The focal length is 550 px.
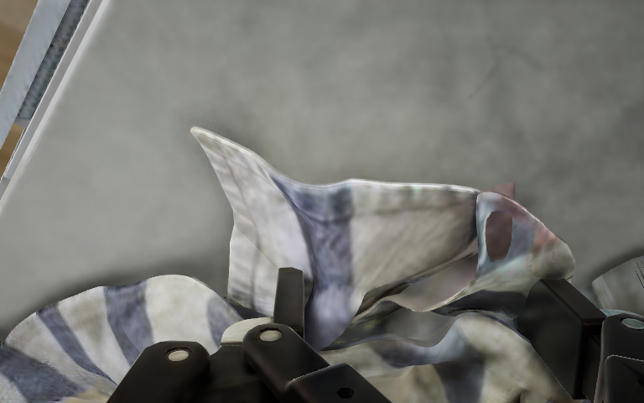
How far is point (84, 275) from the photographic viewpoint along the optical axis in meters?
0.215

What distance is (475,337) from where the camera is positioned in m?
0.164

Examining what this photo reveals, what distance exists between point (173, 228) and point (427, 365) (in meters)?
0.100

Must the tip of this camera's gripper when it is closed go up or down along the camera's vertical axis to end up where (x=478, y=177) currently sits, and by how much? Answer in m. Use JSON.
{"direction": "up", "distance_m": 0.033}

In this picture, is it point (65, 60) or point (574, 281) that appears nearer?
point (574, 281)

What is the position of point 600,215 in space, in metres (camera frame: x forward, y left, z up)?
(0.189, -0.096, -0.005)

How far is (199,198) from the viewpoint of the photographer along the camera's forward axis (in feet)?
0.586

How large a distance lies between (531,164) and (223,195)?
3.81 inches

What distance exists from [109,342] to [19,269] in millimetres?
45

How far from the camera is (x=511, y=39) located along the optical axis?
0.435 feet

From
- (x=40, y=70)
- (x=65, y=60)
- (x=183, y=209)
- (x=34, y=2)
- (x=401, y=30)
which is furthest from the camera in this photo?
(x=34, y=2)

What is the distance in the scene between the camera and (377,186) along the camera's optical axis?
0.394ft

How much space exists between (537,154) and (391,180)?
1.74 inches

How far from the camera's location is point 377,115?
15.1cm

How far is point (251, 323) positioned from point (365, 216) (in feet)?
0.124

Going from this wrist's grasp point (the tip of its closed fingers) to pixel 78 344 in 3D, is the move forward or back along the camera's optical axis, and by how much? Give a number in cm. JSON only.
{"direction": "forward", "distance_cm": 5.0}

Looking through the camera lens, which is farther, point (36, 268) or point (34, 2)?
point (34, 2)

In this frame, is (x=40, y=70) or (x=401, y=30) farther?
(x=40, y=70)

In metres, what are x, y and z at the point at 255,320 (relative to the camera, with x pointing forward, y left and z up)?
(0.134, 0.016, -0.029)

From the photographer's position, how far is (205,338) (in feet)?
0.576

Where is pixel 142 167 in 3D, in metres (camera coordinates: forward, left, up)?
(0.167, 0.055, 0.010)

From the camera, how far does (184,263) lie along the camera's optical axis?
0.209 m

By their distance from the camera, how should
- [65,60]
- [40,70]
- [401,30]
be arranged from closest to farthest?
[401,30] < [65,60] < [40,70]

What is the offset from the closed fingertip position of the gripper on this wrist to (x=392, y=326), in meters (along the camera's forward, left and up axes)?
(0.000, 0.005, -0.013)

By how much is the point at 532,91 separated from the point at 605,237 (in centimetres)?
8.3

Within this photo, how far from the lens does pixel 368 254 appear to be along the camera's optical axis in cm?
13.1

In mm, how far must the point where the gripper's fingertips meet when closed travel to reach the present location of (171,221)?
83
